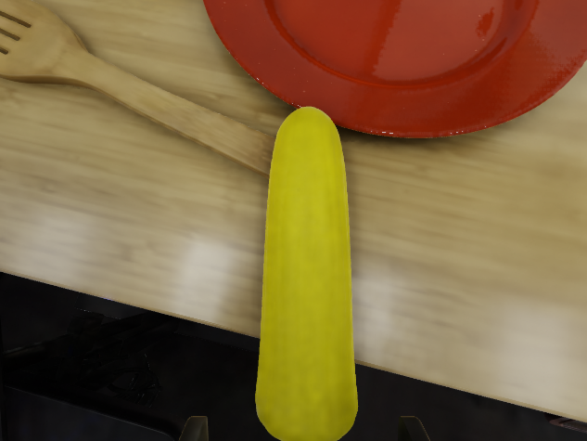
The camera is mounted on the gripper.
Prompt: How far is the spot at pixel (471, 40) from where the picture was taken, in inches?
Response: That's 6.8in.

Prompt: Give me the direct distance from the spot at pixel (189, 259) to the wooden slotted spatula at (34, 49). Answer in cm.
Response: My estimate is 17.5cm.

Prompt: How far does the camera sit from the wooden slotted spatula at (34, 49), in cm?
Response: I'd say 16.8cm.

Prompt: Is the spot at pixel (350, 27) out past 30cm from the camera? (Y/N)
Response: N

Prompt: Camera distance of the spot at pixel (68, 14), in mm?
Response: About 182mm.

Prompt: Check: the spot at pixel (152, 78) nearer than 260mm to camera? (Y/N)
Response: Y

